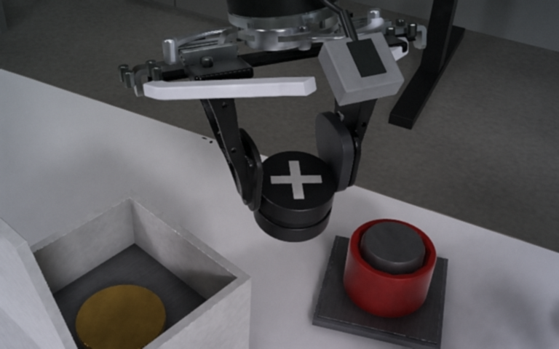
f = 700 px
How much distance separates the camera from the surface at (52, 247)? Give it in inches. 16.8 inches.
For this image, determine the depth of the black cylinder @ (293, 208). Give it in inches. 15.5 inches.
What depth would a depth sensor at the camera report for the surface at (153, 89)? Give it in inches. 13.2 inches.
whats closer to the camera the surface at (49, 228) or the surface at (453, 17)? The surface at (49, 228).
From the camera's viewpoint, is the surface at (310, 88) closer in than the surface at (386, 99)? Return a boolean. True
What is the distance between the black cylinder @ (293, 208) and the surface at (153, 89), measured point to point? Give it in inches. 4.3 inches.
